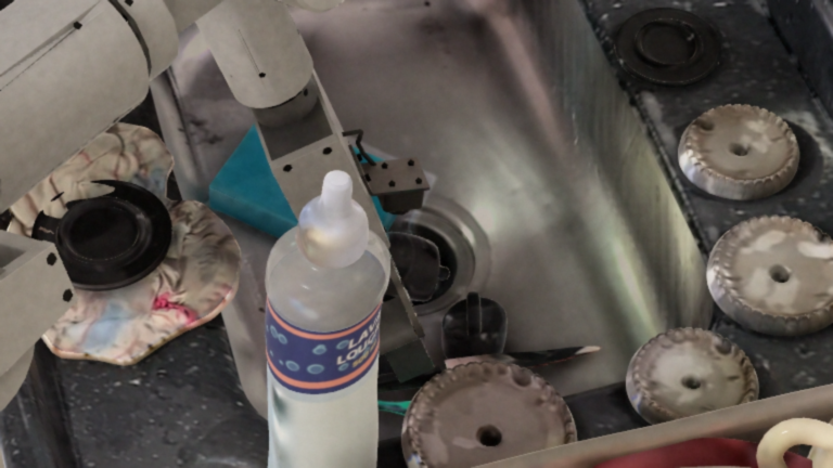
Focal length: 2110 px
how far between the black disc at column 112, row 241 and the small black disc at column 662, row 54
(in metres) Digits only. Answer: 0.4
Can the hand, opened 0.03 m, get around the small black disc at column 662, row 54? Answer: no
Checking: how far is the small black disc at column 662, row 54 from my camera right now (metres)? Digits only. Answer: 1.3
